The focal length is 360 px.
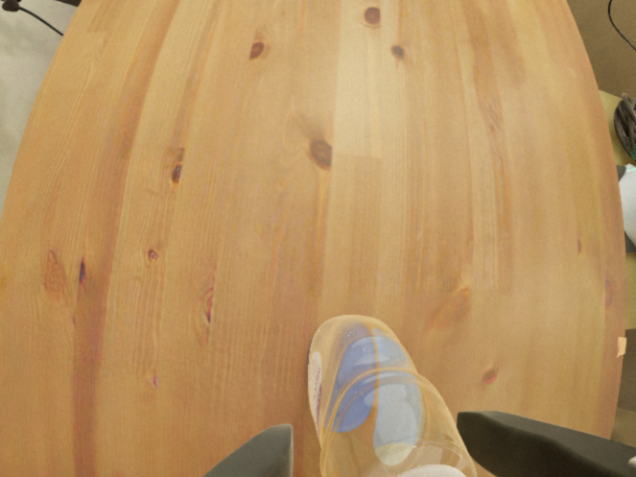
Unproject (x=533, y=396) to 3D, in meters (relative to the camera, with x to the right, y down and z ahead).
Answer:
(0.219, 0.159, 0.294)

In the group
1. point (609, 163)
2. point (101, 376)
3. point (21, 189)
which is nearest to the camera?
point (101, 376)

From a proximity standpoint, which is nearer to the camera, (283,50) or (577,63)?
(283,50)

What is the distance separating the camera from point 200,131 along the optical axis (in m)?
0.323

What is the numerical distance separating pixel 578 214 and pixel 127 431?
0.519 m

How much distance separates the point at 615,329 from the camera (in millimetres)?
310

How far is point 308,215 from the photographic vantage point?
31.4cm

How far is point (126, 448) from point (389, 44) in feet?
1.629

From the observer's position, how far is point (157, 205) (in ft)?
1.012

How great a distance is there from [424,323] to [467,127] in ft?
0.667

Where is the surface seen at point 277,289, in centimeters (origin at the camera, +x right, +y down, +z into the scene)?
(-3.4, 4.3, 30.1)

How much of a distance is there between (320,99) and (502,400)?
344mm

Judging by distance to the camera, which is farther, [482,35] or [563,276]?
[482,35]

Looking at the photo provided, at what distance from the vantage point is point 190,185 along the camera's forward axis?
0.313m

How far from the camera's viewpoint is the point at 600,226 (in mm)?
330

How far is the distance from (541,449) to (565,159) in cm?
37.2

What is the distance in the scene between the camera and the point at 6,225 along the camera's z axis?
29.5cm

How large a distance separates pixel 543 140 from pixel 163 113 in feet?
1.354

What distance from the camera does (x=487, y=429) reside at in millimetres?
109

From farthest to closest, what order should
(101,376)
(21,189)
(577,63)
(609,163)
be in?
(577,63)
(609,163)
(21,189)
(101,376)

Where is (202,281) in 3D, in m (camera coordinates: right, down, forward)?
(-0.100, 0.037, 0.299)

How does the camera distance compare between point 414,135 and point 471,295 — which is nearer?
point 471,295

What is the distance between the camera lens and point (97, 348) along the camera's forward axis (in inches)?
11.10
